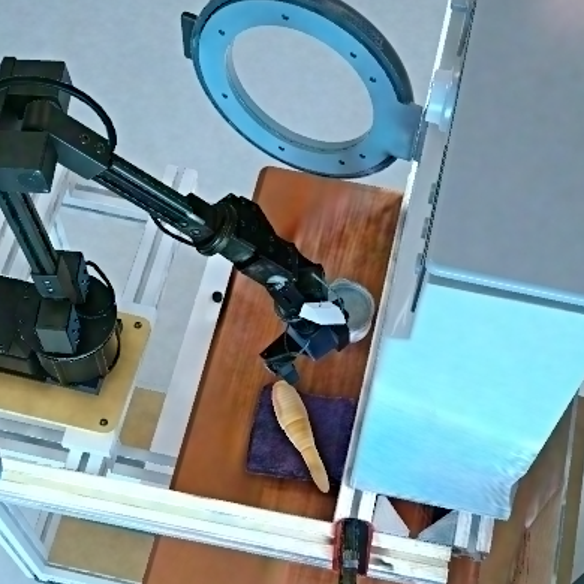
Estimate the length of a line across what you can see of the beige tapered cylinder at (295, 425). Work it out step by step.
Real size ≈ 11.3 cm
Endpoints: (280, 380), (313, 479)
Size in the image = sqrt((313 - 280)^2 + (479 - 380)^2) = 104 px
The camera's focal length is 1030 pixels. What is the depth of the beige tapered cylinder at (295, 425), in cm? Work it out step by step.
Distance from the camera = focal length * real size / size in the image = 1030 * 11.3 / 104 = 111.9 cm
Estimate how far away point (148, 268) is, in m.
1.193
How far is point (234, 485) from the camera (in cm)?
111.8
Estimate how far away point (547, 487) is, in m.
1.036
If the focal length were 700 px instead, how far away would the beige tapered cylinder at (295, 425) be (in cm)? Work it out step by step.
Distance from the camera = focal length * real size / size in the image = 700 * 11.3 / 104 = 76.1 cm
